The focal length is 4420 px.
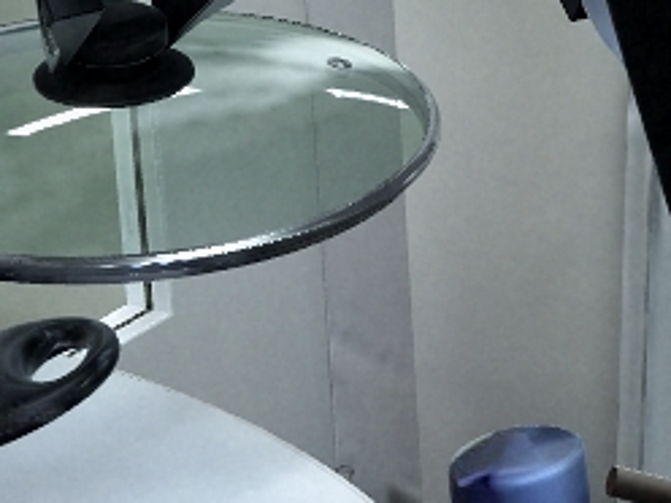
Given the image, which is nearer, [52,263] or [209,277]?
[52,263]

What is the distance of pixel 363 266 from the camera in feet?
10.059

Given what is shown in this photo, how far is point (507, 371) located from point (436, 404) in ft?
0.235

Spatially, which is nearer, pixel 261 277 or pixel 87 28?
pixel 87 28

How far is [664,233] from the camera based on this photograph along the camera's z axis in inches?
115.89

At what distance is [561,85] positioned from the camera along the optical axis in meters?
2.989

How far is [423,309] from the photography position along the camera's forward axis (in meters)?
3.125

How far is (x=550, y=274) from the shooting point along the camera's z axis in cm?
304.9

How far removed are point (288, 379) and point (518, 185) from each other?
20.8 cm

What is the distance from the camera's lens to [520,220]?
304.8 centimetres

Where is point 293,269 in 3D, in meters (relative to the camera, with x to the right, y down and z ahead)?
(-0.028, 0.012, 2.994)

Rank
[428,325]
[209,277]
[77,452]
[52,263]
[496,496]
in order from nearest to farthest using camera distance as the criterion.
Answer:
[496,496]
[52,263]
[77,452]
[209,277]
[428,325]

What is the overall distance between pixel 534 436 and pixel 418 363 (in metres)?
2.300

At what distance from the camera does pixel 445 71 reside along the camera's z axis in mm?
3042

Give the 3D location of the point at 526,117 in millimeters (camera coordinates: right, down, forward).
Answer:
(130, -91, 3015)

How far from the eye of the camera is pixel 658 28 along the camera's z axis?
2.124 feet

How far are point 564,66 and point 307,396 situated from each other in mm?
288
